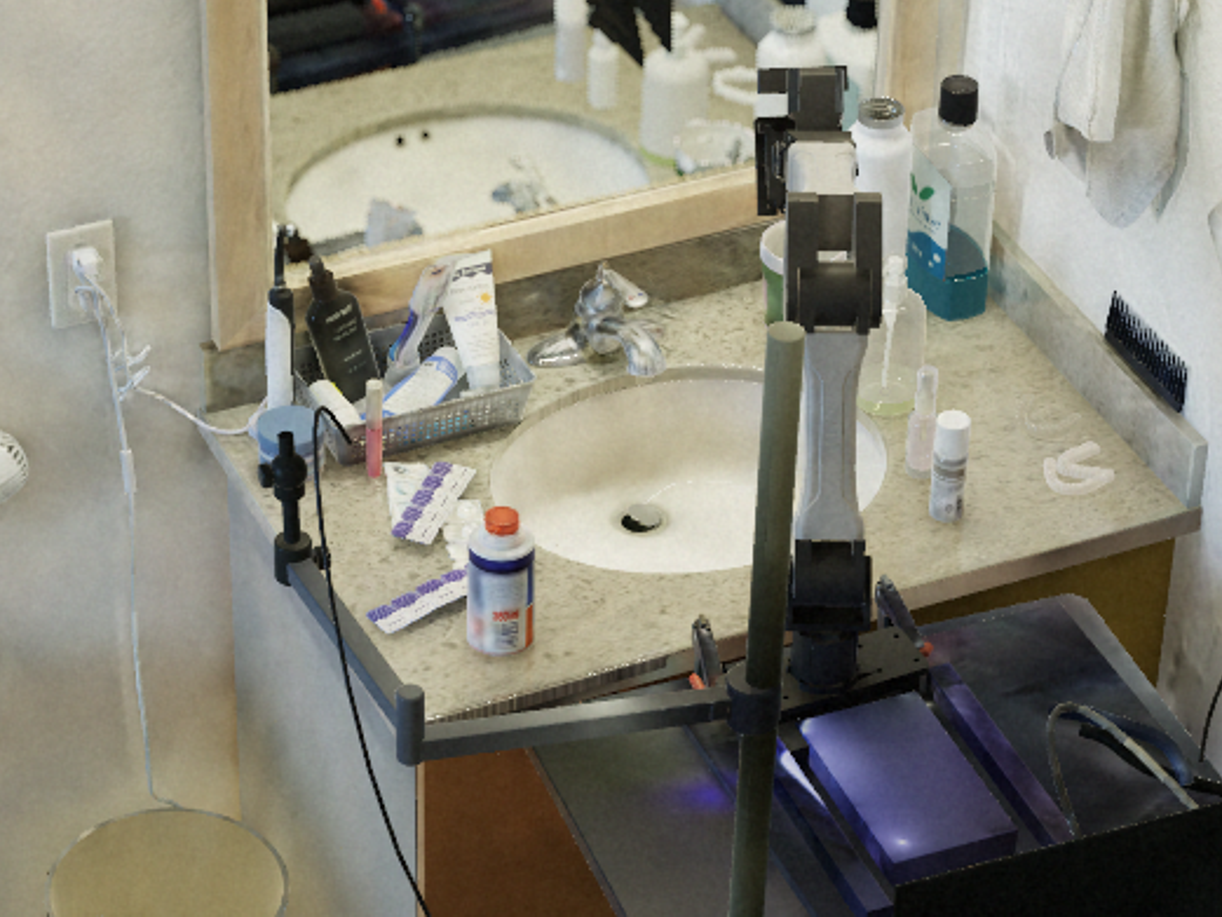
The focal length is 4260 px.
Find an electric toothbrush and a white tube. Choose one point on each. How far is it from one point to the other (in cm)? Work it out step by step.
Electric toothbrush: at (275, 350), depth: about 438.9 cm
White tube: at (477, 273), depth: about 450.3 cm
Offset across the image: about 22.2 cm
Depth offset = 450.3 - 438.9 = 11.4 cm
Distance = sqrt(offset across the image^2 + depth offset^2) = sqrt(22.2^2 + 11.4^2) = 25.0 cm
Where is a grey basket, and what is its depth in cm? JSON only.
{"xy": [460, 409], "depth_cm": 442.1}
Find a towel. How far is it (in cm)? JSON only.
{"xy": [1138, 148], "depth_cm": 424.8}
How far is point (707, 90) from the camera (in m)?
4.540
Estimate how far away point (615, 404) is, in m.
4.574
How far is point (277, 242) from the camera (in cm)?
432.2
